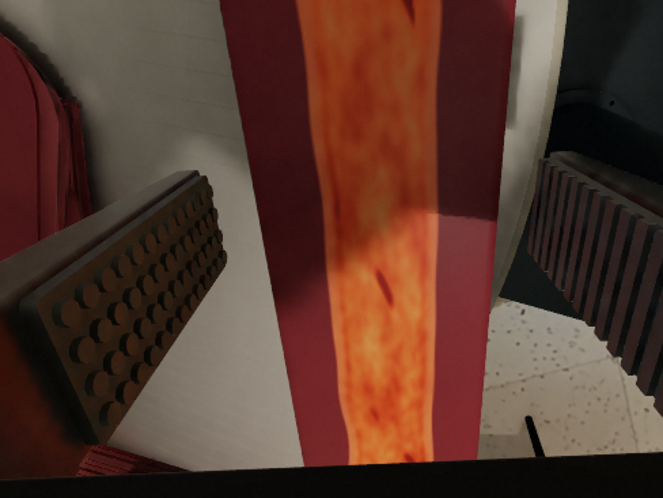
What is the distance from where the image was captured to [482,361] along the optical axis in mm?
118

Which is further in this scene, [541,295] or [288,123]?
[541,295]

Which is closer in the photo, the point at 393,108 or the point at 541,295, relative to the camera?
the point at 393,108

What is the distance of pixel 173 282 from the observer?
7.7 cm

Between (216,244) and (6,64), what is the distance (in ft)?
0.393

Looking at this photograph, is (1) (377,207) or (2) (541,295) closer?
(1) (377,207)

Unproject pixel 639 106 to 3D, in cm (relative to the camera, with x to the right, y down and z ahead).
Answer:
(43.4, -20.0, 57.3)

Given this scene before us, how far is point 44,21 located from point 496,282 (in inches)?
7.81

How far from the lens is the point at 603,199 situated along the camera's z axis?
0.063m

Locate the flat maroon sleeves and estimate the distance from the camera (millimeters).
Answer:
[60, 147], 168 millimeters

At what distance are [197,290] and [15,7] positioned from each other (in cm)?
14.6

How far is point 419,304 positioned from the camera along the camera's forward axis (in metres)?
0.112

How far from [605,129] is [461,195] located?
1.482ft

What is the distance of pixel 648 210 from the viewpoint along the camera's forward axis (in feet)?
0.185

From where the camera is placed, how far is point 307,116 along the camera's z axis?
0.095 metres

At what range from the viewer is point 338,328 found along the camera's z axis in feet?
0.384

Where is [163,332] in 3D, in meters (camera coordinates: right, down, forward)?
(-0.027, 0.014, 0.071)

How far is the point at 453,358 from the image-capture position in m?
0.118
